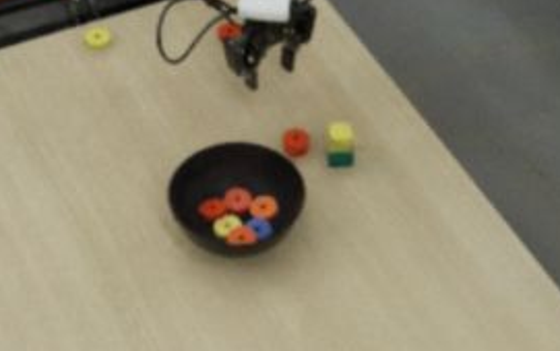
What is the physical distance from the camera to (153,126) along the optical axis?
5.748 feet

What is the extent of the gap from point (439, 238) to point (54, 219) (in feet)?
1.617

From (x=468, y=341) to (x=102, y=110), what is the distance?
611mm

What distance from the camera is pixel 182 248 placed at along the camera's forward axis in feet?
5.290

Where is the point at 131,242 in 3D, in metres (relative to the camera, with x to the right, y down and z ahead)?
(-0.186, 0.085, 1.618)

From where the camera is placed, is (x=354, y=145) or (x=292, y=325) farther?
(x=354, y=145)

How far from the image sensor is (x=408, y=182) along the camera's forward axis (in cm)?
169.1

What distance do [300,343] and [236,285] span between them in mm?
117

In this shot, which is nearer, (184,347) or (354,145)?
(184,347)

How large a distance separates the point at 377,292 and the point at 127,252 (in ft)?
1.043

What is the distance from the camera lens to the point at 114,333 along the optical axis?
152.7 cm

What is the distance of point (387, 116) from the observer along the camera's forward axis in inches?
69.81

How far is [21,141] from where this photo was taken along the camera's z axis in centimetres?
173.0

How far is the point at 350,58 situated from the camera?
1.851 m

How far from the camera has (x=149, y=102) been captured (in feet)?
5.851

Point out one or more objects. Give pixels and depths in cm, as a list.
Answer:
- black bowl (288, 190): 163.9 cm

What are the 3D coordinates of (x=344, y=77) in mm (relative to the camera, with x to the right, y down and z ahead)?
(93, -143, 1824)

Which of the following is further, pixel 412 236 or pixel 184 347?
pixel 412 236
